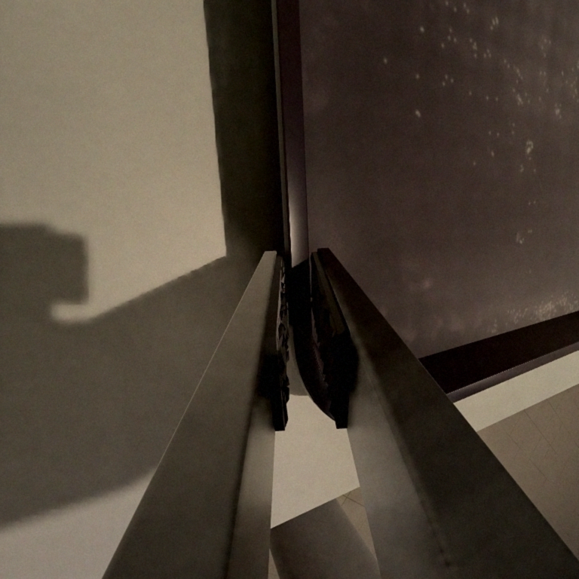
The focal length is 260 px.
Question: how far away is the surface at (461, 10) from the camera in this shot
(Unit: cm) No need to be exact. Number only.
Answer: 12

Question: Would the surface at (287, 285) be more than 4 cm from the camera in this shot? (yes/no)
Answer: yes

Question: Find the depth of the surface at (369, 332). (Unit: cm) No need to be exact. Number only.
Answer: 4

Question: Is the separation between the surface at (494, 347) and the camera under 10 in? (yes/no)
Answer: yes

